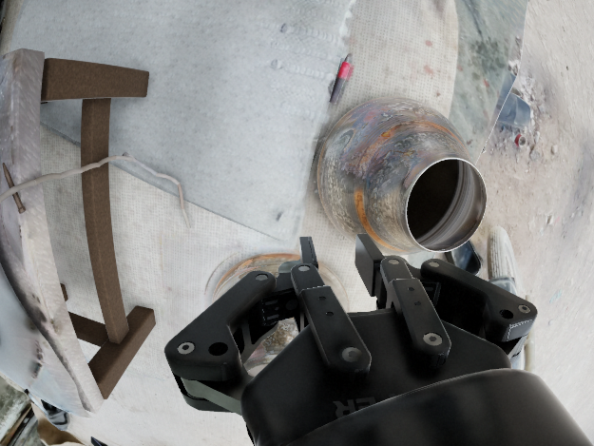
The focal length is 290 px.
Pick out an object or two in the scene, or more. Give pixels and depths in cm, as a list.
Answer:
- small red gray pen [344, 64]: 37.7 cm
- weathered metal pot [385, 195]: 31.6 cm

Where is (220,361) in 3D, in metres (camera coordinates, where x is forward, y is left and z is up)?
(0.072, 0.021, -0.039)

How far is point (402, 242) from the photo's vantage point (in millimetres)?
343

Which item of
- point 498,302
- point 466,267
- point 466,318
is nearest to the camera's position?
point 498,302

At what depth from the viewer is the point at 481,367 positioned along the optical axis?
6.4cm

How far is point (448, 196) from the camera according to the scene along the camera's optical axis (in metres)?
0.463

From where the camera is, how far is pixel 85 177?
308 millimetres

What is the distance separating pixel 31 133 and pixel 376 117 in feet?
1.298

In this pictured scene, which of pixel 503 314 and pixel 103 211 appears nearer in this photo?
pixel 503 314

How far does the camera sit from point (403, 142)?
1.020 ft

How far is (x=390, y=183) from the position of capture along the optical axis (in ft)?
1.014

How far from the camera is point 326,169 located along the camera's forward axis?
0.400m

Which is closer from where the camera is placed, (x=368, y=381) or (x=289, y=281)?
(x=368, y=381)

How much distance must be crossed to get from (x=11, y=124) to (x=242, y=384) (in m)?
0.287

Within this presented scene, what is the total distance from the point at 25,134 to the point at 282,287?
271 millimetres

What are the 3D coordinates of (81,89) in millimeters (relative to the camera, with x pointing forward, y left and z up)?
(234, 241, 149)

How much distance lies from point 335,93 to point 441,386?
41.9cm

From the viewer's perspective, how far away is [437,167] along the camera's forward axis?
0.445 m
